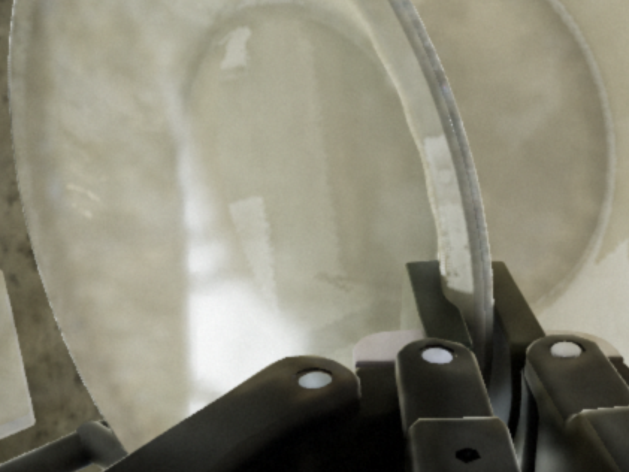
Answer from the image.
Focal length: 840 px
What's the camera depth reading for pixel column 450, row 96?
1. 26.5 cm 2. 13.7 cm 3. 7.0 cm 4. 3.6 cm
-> 2
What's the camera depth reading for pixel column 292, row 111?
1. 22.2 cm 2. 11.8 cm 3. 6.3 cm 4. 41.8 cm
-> 1
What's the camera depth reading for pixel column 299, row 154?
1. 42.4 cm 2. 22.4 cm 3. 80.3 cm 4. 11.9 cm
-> 2
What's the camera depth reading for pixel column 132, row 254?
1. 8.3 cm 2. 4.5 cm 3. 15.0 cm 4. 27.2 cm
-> 4
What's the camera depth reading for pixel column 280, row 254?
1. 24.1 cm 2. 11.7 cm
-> 1
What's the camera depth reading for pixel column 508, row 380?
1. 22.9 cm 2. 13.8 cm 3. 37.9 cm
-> 2
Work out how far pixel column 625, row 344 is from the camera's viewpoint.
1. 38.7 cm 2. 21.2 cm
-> 2
